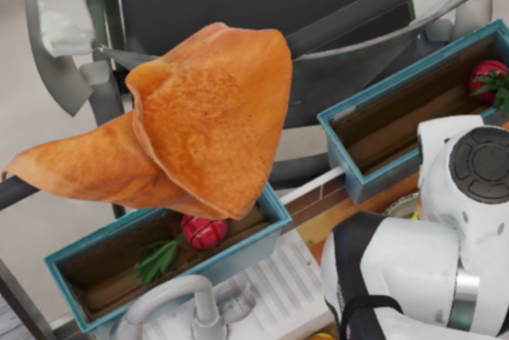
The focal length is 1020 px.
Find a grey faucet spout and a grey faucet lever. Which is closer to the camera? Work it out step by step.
Grey faucet spout: at (128, 336), depth: about 109.8 cm
Grey faucet lever: at (238, 305), depth: about 121.4 cm
Comparison: 109.8 < 121.4
Closer: grey faucet spout
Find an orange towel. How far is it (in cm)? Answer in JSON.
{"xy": [221, 87], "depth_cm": 81.1}
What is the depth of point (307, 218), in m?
1.309
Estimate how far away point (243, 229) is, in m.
1.180
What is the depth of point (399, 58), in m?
1.549
